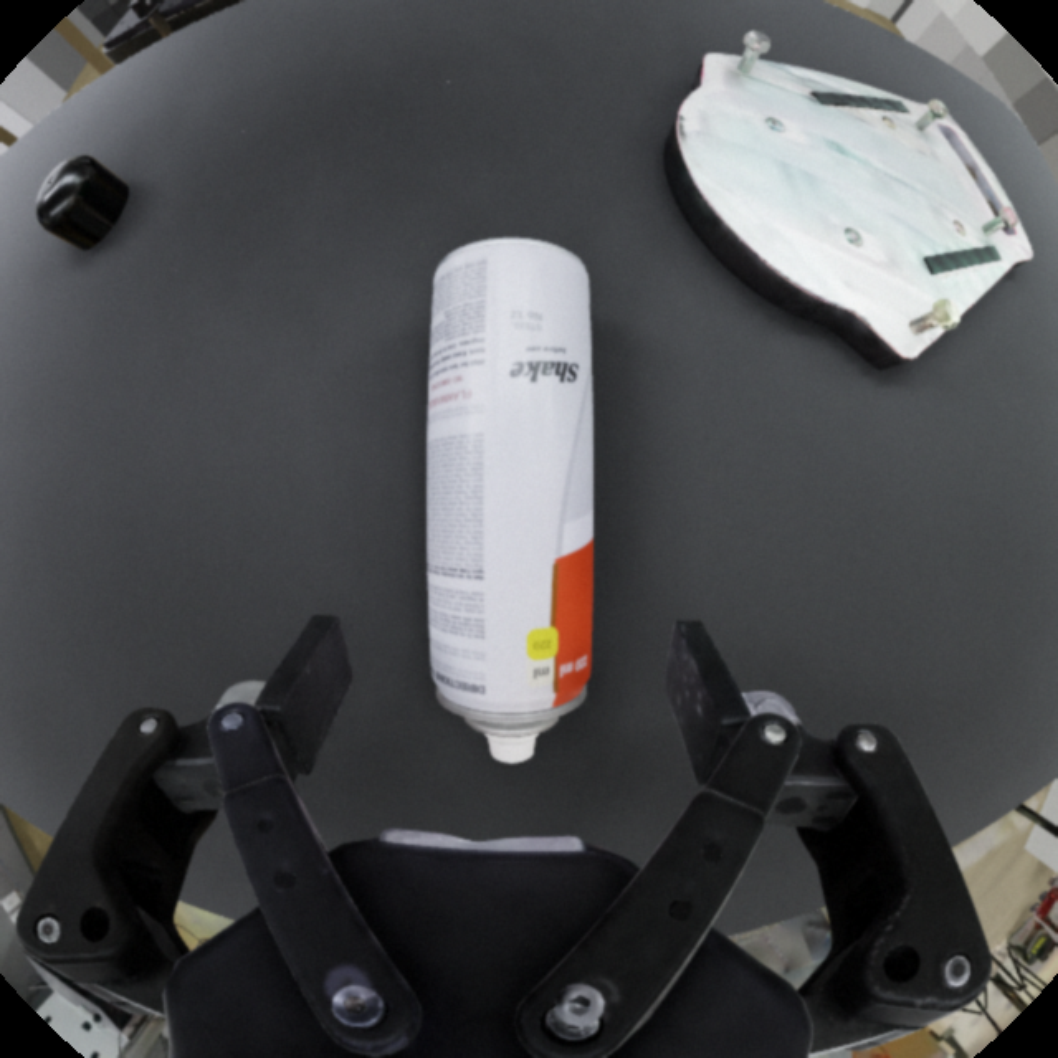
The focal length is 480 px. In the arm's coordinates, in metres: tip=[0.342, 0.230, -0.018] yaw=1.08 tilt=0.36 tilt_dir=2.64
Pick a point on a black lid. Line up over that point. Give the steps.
Black lid: at (90, 217)
Going straight down, the gripper lands at: (511, 592)
Error right in the image: about -0.253 m
Error up in the image: about 0.207 m
Image right, in the arm's axes = (cos(yaw), sin(yaw)) = (cos(1.08), sin(1.08)) = (0.471, 0.882)
Image up, in the arm's axes = (-sin(yaw), cos(yaw)) = (-0.882, 0.471)
Move = error right * image right + error up * image up = -0.253 * (0.471, 0.882) + 0.207 * (-0.882, 0.471) = (-0.302, -0.126) m
New position = tip + move = (0.342, 0.230) + (-0.302, -0.126) = (0.040, 0.104) m
Distance to move = sqrt((-0.302)^2 + (-0.126)^2) = 0.327 m
Already lined up (within 0.02 m)? 0.327 >= 0.02, so no
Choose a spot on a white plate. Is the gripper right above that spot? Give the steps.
White plate: at (910, 232)
Going straight down, the gripper lands at: (511, 592)
Error right in the image: about 0.196 m
Error up in the image: about 0.175 m
Image right, in the arm's axes = (cos(yaw), sin(yaw)) = (cos(1.08), sin(1.08)) = (0.471, 0.882)
Image up, in the arm's axes = (-sin(yaw), cos(yaw)) = (-0.882, 0.471)
Move = error right * image right + error up * image up = 0.196 * (0.471, 0.882) + 0.175 * (-0.882, 0.471) = (-0.062, 0.255) m
New position = tip + move = (0.342, 0.230) + (-0.062, 0.255) = (0.280, 0.485) m
Distance to move = sqrt((-0.062)^2 + 0.255^2) = 0.262 m
Lined up (within 0.02 m)? 0.262 >= 0.02, so no
